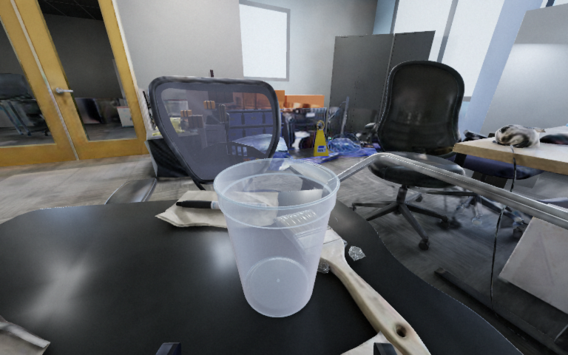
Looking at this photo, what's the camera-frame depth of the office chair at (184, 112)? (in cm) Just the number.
81.3
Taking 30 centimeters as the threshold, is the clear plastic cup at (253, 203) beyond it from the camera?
no
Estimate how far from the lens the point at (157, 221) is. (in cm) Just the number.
28.6
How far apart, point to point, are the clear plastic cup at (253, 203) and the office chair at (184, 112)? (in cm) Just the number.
78.2
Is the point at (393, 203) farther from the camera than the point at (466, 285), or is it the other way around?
point at (393, 203)
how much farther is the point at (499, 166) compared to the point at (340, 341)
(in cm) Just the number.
113.8
